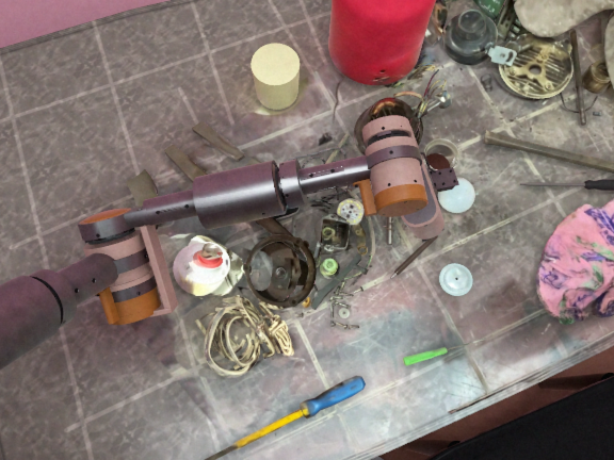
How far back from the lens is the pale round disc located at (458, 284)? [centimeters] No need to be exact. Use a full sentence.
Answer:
The z-distance from the camera to the pale round disc located at (458, 284) is 94 centimeters.
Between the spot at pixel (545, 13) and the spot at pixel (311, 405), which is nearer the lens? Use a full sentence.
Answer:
Between the spot at pixel (311, 405) and the spot at pixel (545, 13), the lens is nearest to the spot at pixel (311, 405).
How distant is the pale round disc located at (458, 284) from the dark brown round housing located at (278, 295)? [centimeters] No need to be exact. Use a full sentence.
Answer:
A string stretched from the dark brown round housing located at (278, 295) to the pale round disc located at (458, 284) would measure 27 centimeters.
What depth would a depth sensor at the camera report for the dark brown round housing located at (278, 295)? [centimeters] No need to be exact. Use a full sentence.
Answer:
The dark brown round housing located at (278, 295) lies at roughly 92 centimeters from the camera.
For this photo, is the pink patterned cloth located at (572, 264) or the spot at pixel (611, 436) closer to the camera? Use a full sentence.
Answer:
Looking at the pink patterned cloth located at (572, 264) and the spot at pixel (611, 436), what sits nearer the lens is the pink patterned cloth located at (572, 264).
